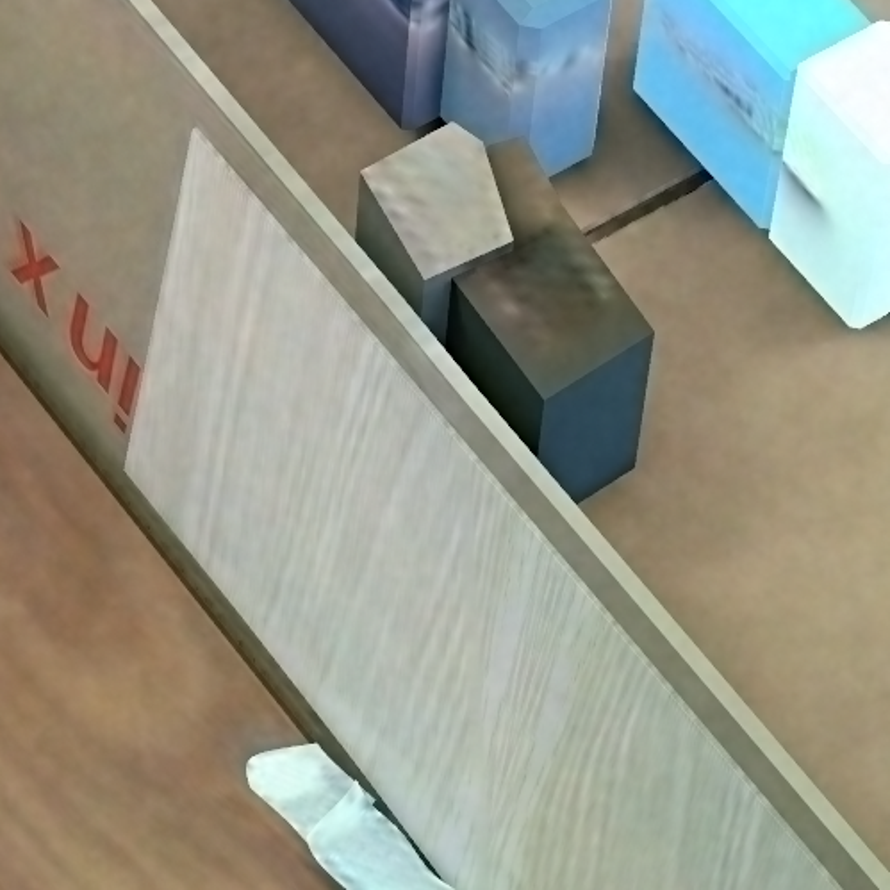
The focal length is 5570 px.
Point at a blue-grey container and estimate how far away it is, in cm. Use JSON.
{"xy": [498, 91], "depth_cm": 143.4}
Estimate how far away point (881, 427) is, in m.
1.419
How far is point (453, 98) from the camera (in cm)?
146.0
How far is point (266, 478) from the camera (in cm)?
144.1
